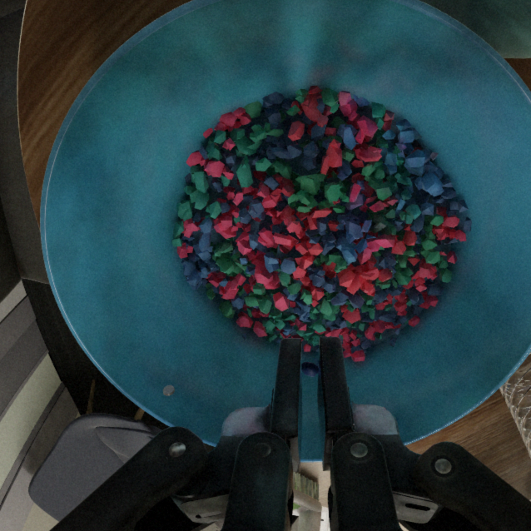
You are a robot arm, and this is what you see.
I need to move sideways to line up with the blue bowl seen at x=511, y=176, and the move is 65 millimeters right.
Relative to the camera, the blue bowl seen at x=511, y=176 sits at a depth of 99 millimeters.
